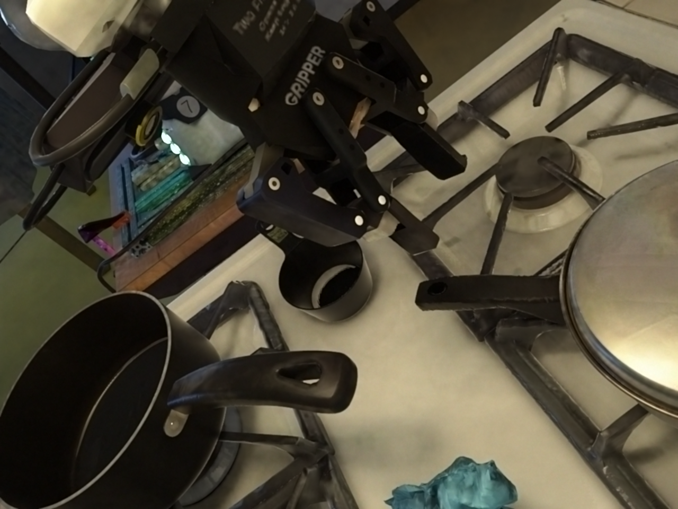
**Depth of the black pot at pixel (104, 379) from the viewer in inches?**
22.3 inches

**Identify the one closer to the camera: the surface at (237, 31) or the surface at (527, 501).**
the surface at (237, 31)

**Distance of the burner grate at pixel (313, 437) from the lens in inches?**
17.6 inches

**is the surface at (650, 255) more distant from the lens than the surface at (466, 113)**
no

**Compared with the surface at (38, 358), is the surface at (345, 395) farther from the camera?**
no

**Judging from the image, how far is the black pot at pixel (104, 379) from the burner grate at pixel (313, 437) in inches?**
9.5 inches

